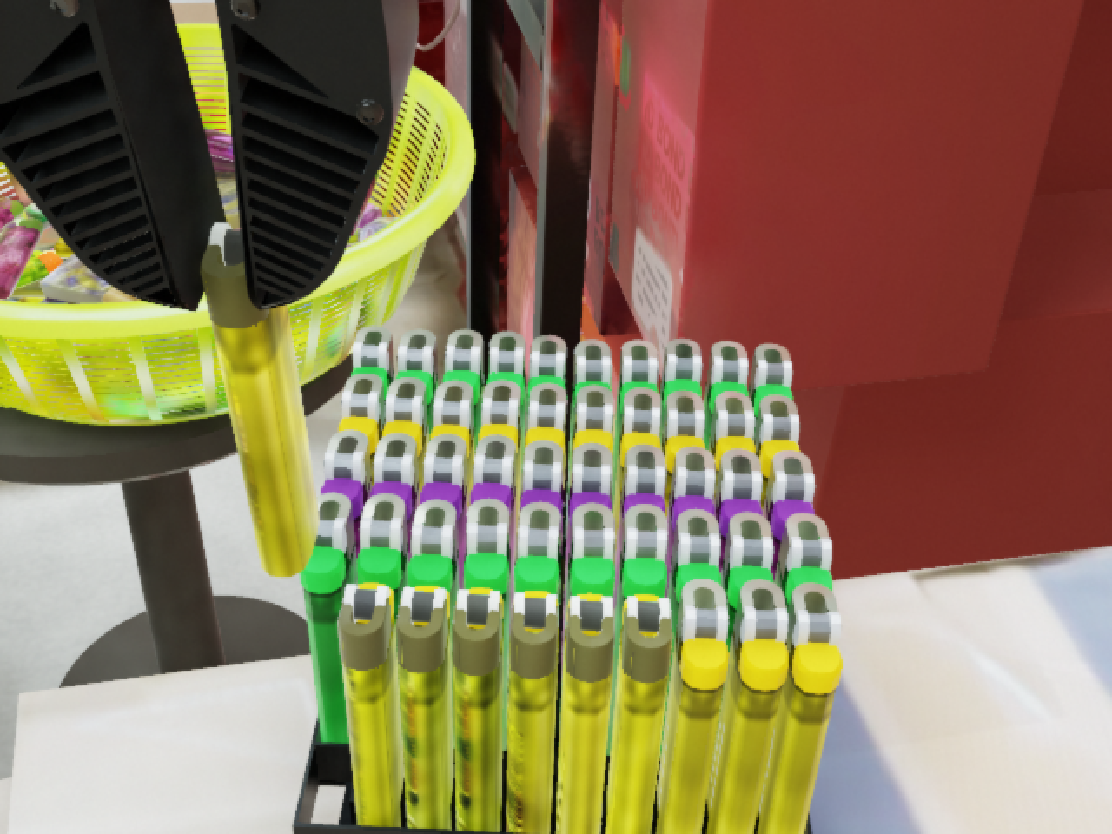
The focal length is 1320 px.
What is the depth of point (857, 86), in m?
0.737
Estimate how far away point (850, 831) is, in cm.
33.3
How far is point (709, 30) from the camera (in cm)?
70.0
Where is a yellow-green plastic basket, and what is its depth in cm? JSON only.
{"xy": [70, 318], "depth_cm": 59.4}
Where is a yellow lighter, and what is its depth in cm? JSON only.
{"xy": [530, 669], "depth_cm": 27.6}
